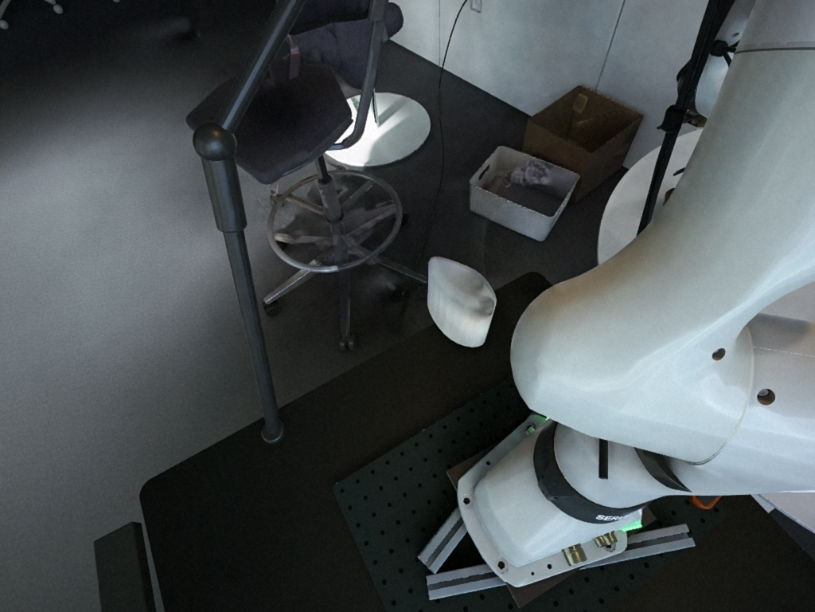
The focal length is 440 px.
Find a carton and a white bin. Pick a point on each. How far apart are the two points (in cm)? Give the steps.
Carton: at (581, 131), depth ≈ 215.3 cm
White bin: at (513, 198), depth ≈ 202.7 cm
Difference in the image plane ≈ 50.8 cm
Depth difference = 215.3 - 202.7 = 12.6 cm
Straight-line distance = sqrt(difference in the image plane^2 + depth difference^2) = sqrt(50.8^2 + 12.6^2) = 52.3 cm
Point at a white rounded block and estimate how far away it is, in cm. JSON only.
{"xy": [455, 314], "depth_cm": 68.0}
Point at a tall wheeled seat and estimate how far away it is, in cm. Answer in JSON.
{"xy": [308, 120], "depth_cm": 130.1}
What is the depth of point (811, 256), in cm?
20.7
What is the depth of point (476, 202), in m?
1.926
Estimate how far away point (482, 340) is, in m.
0.721
